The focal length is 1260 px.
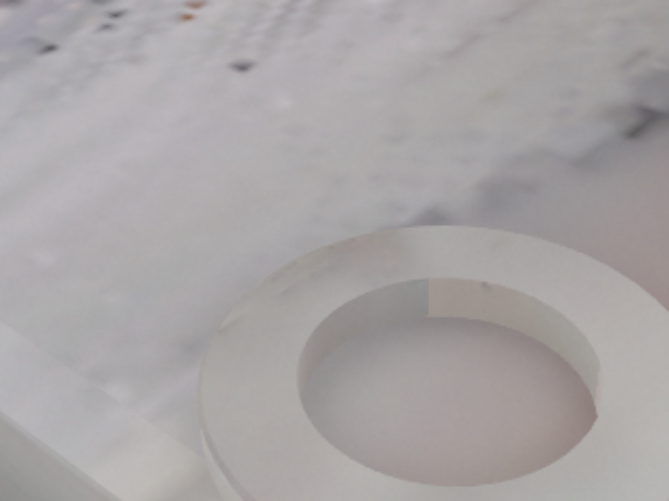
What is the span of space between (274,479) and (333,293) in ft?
0.178

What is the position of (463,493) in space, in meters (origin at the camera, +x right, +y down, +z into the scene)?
(0.023, 0.044, 0.226)

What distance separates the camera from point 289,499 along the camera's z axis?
0.226 metres

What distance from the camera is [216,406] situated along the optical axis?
24.5 cm

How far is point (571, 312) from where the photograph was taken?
26.5 centimetres

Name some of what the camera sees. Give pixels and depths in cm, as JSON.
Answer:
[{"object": "white tape roll", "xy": [477, 276], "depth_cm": 27.5}]

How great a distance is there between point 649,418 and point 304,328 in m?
0.071

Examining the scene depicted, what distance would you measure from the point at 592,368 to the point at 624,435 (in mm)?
24

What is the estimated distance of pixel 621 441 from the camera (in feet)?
0.772

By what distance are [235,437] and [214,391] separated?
14mm

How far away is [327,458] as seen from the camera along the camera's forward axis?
233 millimetres

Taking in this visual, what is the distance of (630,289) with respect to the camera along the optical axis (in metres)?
0.270

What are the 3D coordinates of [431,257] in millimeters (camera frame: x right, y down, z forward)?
(21, 2, 280)

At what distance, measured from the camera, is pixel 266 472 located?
0.231m

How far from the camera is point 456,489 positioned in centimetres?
22.7
